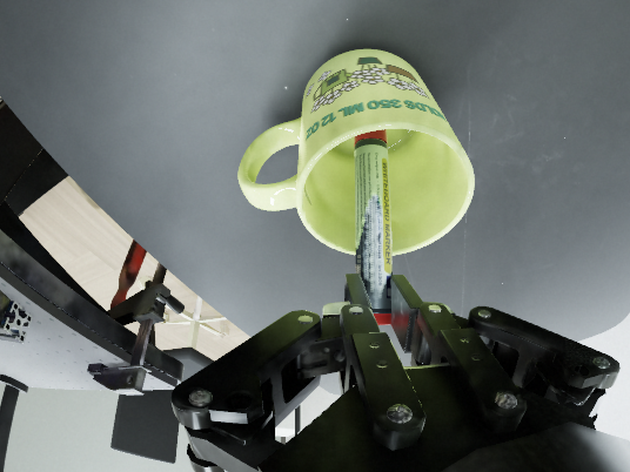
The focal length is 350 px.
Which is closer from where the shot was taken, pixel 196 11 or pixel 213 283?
pixel 196 11

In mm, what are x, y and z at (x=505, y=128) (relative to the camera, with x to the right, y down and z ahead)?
(145, -83, 231)

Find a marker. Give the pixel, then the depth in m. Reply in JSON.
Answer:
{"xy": [372, 197], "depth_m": 0.165}

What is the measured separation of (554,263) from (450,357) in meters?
0.380

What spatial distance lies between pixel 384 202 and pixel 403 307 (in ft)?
0.175

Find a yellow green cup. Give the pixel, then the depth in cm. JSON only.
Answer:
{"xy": [417, 140], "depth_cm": 22.5}

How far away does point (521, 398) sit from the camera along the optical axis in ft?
0.212

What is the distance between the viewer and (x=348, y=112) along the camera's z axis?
14.3 cm

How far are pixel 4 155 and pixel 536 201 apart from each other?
562 millimetres

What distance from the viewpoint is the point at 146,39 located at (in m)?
0.180

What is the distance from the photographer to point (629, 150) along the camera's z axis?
0.231 meters

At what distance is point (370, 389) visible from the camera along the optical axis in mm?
72

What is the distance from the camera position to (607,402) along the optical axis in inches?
26.95

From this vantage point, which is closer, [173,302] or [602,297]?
[602,297]

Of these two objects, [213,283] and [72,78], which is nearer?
[72,78]

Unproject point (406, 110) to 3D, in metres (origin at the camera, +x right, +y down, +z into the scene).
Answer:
(0.037, -0.052, 0.136)

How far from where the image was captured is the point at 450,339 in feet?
0.302

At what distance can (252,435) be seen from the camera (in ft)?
0.233

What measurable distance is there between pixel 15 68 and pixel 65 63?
0.051 meters
